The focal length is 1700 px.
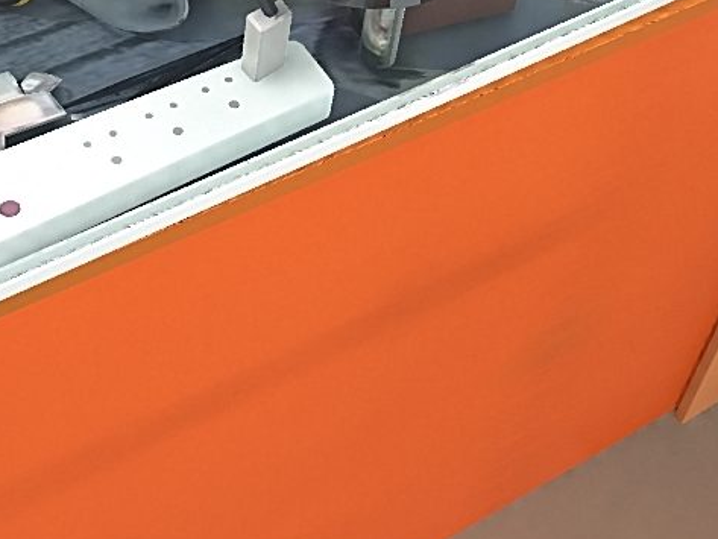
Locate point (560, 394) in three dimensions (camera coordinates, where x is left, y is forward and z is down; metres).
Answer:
(-0.201, 1.705, 0.124)

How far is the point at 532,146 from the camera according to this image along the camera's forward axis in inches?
50.49

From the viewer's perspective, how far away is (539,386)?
165.5cm

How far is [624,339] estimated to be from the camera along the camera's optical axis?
1.70m

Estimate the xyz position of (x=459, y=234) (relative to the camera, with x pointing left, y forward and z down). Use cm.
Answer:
(-7.8, 131.7, -2.7)

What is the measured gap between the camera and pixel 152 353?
3.850 feet

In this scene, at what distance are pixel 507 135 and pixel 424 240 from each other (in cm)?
10.6

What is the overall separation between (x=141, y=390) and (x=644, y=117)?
1.517ft

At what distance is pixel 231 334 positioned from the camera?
48.04 inches

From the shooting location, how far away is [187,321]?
1.17 metres

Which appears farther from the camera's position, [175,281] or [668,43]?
[668,43]

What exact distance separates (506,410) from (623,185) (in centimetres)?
30.9

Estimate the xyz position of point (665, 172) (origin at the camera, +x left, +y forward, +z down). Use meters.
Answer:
(-0.265, 1.464, -0.084)

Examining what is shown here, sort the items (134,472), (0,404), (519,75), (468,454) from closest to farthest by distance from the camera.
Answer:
1. (0,404)
2. (519,75)
3. (134,472)
4. (468,454)

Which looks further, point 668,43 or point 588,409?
point 588,409

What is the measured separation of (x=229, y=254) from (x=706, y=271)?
2.324ft

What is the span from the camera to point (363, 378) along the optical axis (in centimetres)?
140.5

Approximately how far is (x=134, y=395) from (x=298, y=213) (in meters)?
0.18

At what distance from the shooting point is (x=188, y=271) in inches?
44.24

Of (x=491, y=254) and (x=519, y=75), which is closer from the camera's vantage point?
(x=519, y=75)

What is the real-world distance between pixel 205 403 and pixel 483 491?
57.3 cm

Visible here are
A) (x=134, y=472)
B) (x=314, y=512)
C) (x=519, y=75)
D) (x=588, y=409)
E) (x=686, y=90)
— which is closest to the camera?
(x=519, y=75)

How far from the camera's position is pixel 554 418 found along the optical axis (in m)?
1.75
